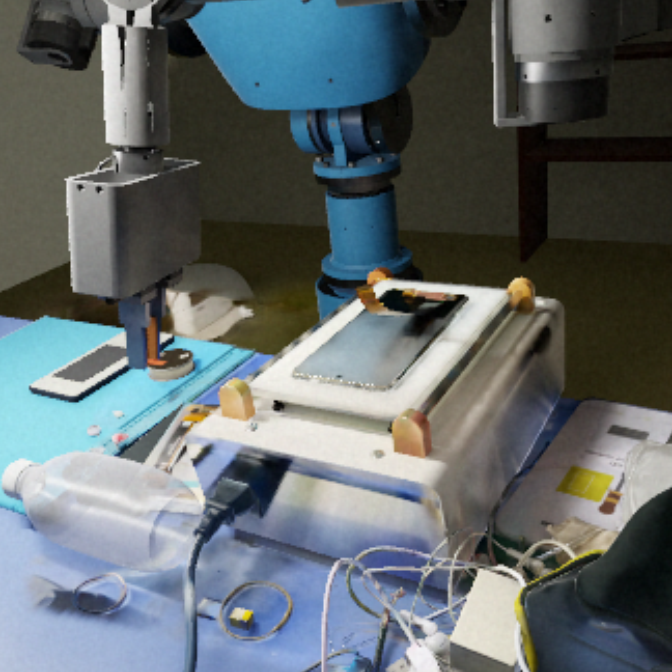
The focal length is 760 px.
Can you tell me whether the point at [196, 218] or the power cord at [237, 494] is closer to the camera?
The power cord at [237, 494]
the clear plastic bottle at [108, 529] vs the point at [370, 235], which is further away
The point at [370, 235]
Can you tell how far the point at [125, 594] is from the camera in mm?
502 mm
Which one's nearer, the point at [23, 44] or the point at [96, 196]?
The point at [96, 196]
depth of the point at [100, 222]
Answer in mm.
533 mm
